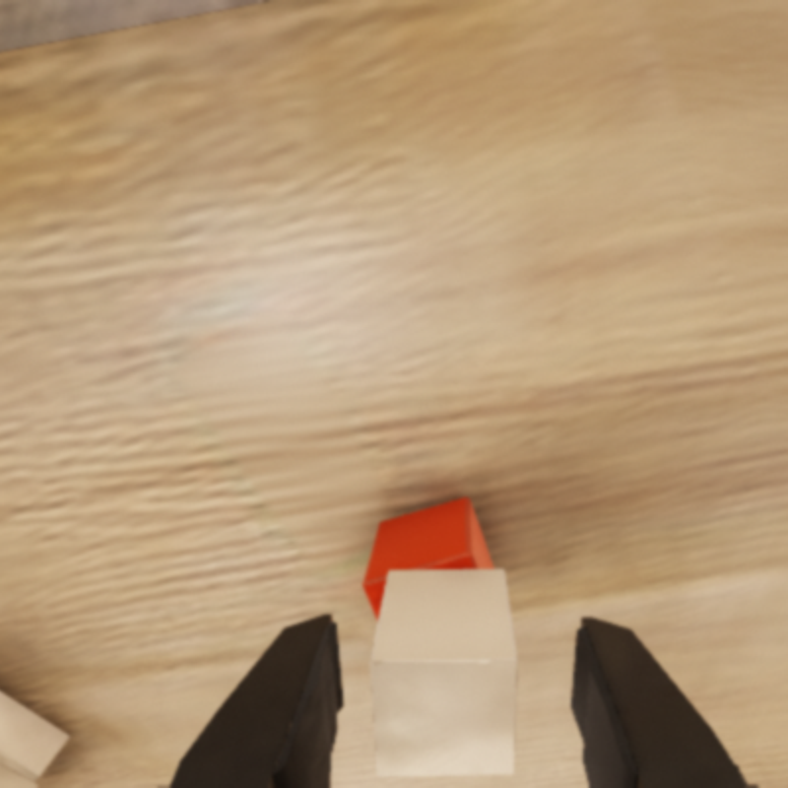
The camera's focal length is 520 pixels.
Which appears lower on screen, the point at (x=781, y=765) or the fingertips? The point at (x=781, y=765) is lower in the image.
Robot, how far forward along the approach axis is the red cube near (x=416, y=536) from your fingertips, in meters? Depth-wise, along the approach, the red cube near (x=416, y=536) lies in front of the fingers by 0.031m.
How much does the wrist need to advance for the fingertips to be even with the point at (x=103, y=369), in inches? Moving straight along its axis, the tool tip reaches the level of the point at (x=103, y=369) after 1.8in.
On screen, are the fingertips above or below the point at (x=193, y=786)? In the image, the fingertips are above the point at (x=193, y=786).
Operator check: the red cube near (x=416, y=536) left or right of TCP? With respect to the fingers, the red cube near (x=416, y=536) is located on the left.
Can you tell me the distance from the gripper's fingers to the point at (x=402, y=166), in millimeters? Measured from the fingertips, the point at (x=402, y=166) is 118mm away.
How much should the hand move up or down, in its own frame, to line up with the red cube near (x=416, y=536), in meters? In the gripper's frame, the vertical correction needed to align with the red cube near (x=416, y=536) is 0.011m up.
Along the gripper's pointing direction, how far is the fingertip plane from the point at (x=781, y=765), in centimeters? The axial distance from the jaws to the point at (x=781, y=765) is 4.8cm.
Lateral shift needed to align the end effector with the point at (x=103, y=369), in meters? The off-center distance of the point at (x=103, y=369) from the gripper centerline is 0.100m to the left.
